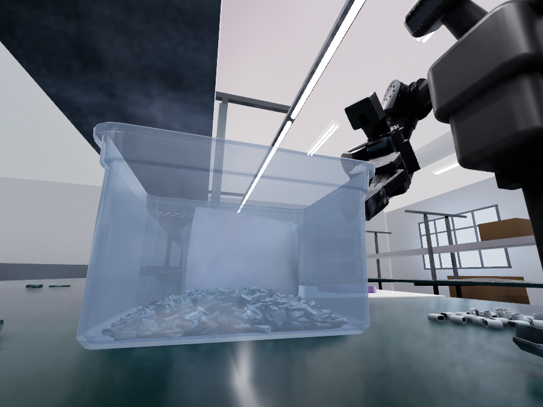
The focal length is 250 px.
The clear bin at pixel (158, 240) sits 5.9 in from the camera.
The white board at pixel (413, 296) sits 19.2 in from the camera.
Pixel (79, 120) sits 23.4 in from the camera.
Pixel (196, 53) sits 15.9 in from the camera.
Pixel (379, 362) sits 4.7 in from the camera.
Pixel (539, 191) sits 22.9 in from the camera.
